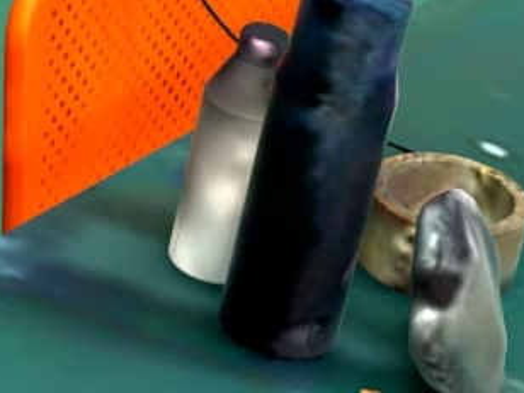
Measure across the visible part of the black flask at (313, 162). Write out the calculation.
Actual size ≈ 6.5 cm
Edges: (257, 148), (377, 178)
Apparent size = sqrt((377 - 257)^2 + (178 - 148)^2) = 124 px
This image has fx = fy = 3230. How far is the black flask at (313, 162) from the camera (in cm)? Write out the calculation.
Depth = focal length * actual size / apparent size = 3230 * 6.5 / 124 = 169.3 cm
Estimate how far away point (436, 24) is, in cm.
214.6
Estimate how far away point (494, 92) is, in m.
2.069
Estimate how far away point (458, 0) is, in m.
2.188
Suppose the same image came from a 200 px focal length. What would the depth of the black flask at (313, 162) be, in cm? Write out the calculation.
Depth = focal length * actual size / apparent size = 200 * 6.5 / 124 = 10.5 cm
